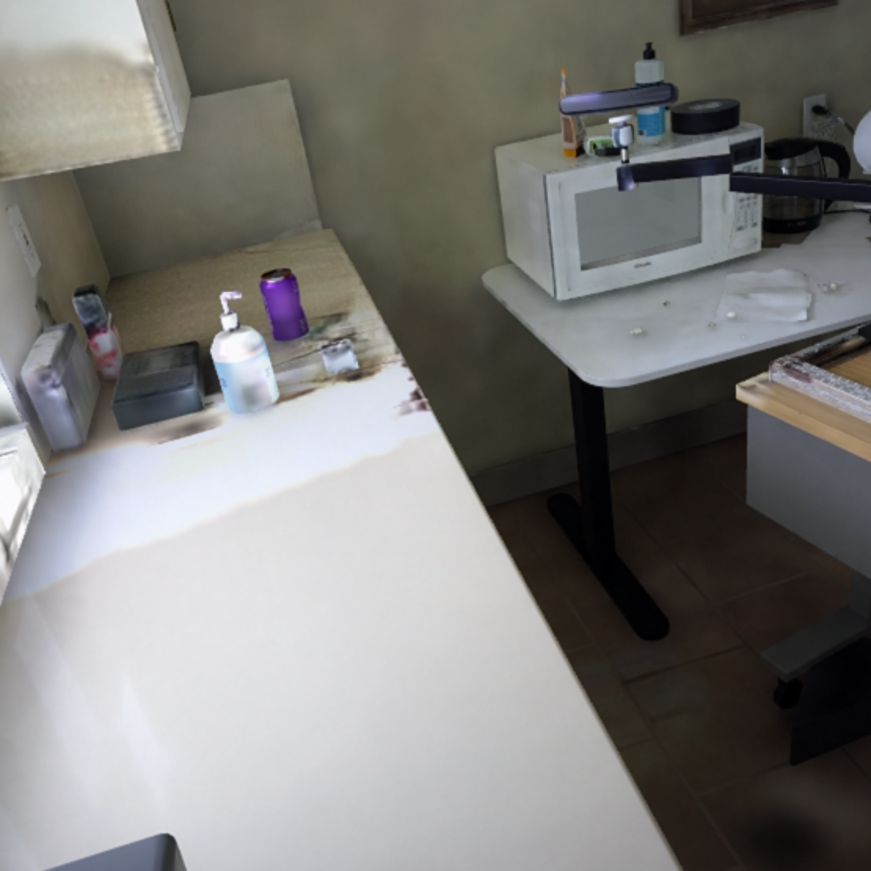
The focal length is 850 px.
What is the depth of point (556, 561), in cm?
235.9
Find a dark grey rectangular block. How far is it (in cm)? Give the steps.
Pixel: (181, 385)
Opposite edges: (113, 394), (205, 376)
Size in the image = sqrt((205 - 113)^2 + (394 - 376)^2) = 94 px
Actual size ≈ 14.5 cm
Depth = focal length * actual size / size in the image = 850 * 14.5 / 94 = 131.1 cm
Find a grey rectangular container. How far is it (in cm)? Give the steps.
Pixel: (66, 379)
Opposite edges: (40, 334), (86, 438)
Size in the image = sqrt((86 - 40)^2 + (438 - 334)^2) = 114 px
Actual size ≈ 18.1 cm
Depth = focal length * actual size / size in the image = 850 * 18.1 / 114 = 135.0 cm
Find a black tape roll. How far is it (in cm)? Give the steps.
Pixel: (680, 124)
Opposite edges: (670, 116), (739, 116)
Size in the image = 739 - 670 = 69 px
Actual size ≈ 15.2 cm
Depth = focal length * actual size / size in the image = 850 * 15.2 / 69 = 187.2 cm
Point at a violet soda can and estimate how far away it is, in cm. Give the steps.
Pixel: (284, 292)
Opposite edges: (275, 270), (292, 340)
Size in the image = sqrt((292 - 275)^2 + (340 - 270)^2) = 72 px
Actual size ≈ 12.6 cm
Depth = focal length * actual size / size in the image = 850 * 12.6 / 72 = 148.8 cm
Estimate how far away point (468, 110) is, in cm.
212.5
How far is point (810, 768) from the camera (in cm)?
167.8
